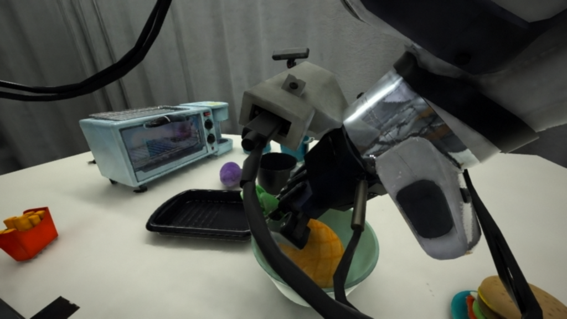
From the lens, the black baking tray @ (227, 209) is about 46.5 centimetres away.
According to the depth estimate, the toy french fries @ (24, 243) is 34.1 centimetres from the camera.
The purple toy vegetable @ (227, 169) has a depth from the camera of 55.2 centimetres.
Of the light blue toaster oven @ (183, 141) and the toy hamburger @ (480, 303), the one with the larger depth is the light blue toaster oven.
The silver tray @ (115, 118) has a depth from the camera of 56.5 centimetres.
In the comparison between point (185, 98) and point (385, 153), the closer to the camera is point (385, 153).
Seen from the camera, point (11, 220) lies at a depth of 34.4 centimetres.
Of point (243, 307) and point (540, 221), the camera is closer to point (243, 307).
